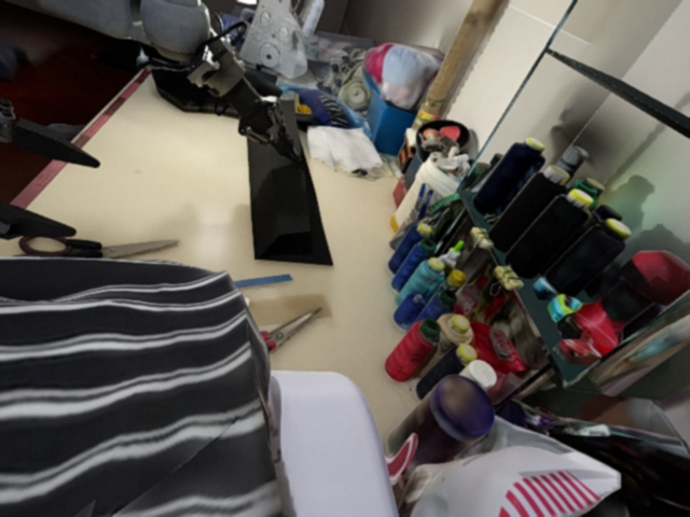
Depth reading at the surface at 36,318?
A) 28.0 centimeters
B) 13.2 centimeters
C) 6.2 centimeters
B
Does the brown cardboard roll seen at 450,81 or the black thread spool seen at 604,249 sit farther from the camera?
A) the brown cardboard roll
B) the black thread spool
A
If I'm looking through this camera, how far away is the surface at 437,122?
A) 87.1 centimeters
B) 159.4 centimeters
A
Quick one: depth of the surface at 12,348?
A) 8.2 centimeters
B) 12.1 centimeters
C) 5.6 centimeters
B
Estimate the distance from the camera to the surface at 527,383.
A) 193.3 centimeters
B) 89.9 centimeters
C) 41.8 centimeters
C
